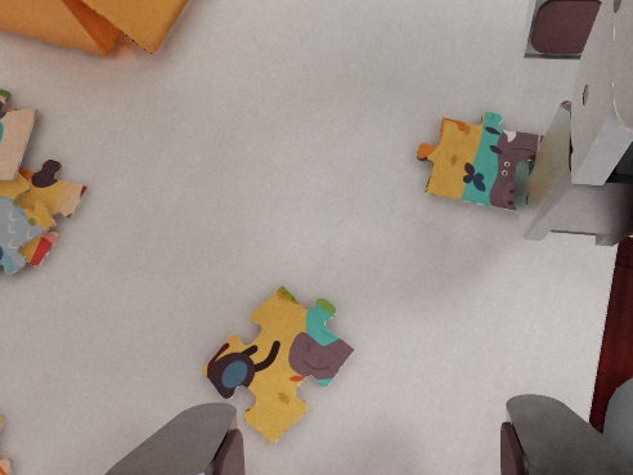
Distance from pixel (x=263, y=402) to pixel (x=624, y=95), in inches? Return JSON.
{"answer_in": 8.4}
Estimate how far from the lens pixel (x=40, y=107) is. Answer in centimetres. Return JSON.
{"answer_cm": 34.4}
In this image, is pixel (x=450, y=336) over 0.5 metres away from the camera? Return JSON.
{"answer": false}
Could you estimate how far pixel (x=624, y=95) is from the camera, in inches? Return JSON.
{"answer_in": 3.0}
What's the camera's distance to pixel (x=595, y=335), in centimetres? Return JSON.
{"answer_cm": 23.2}
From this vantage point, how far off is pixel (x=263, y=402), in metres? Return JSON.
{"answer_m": 0.247}
